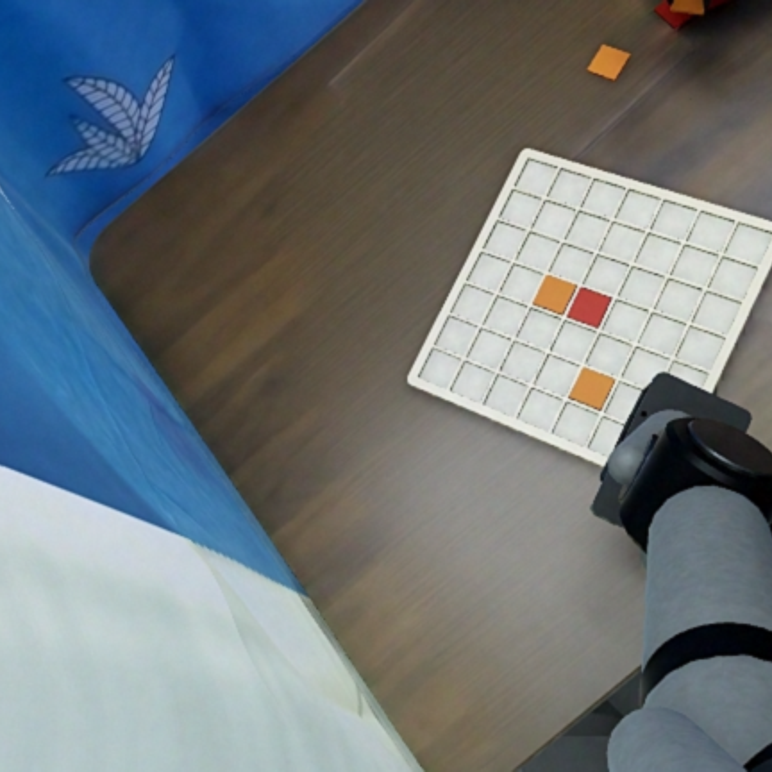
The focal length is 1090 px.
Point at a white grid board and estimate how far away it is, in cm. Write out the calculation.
Location: (676, 304)
Endpoints: (535, 439), (653, 186)
Apparent span = √((653 - 535)² + (439 - 186)²) = 279 px
Real span ≈ 22.0 cm
Distance from the camera = focal length · real span / apparent span = 1090 · 22.0 / 279 = 85.9 cm
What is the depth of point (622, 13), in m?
0.911
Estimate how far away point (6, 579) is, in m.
0.437
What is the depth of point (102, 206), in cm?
109.6
